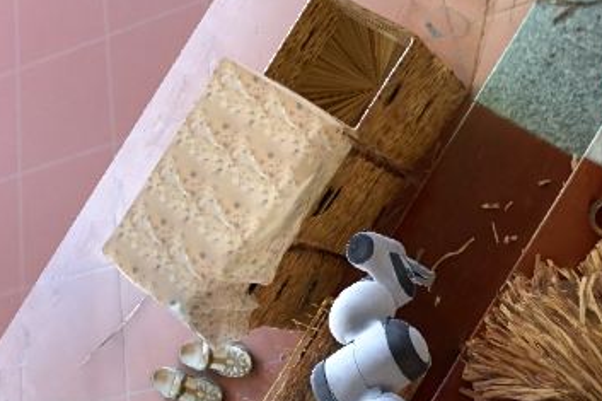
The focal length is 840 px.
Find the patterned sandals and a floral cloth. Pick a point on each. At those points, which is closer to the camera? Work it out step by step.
Patterned sandals: pixel (239, 362), depth ≈ 239.4 cm
Floral cloth: pixel (225, 145), depth ≈ 197.1 cm
Comparison: 197.1 < 239.4
Closer to the camera: floral cloth
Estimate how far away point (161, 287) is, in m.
1.93
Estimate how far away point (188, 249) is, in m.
1.94
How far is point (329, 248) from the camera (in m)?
2.21
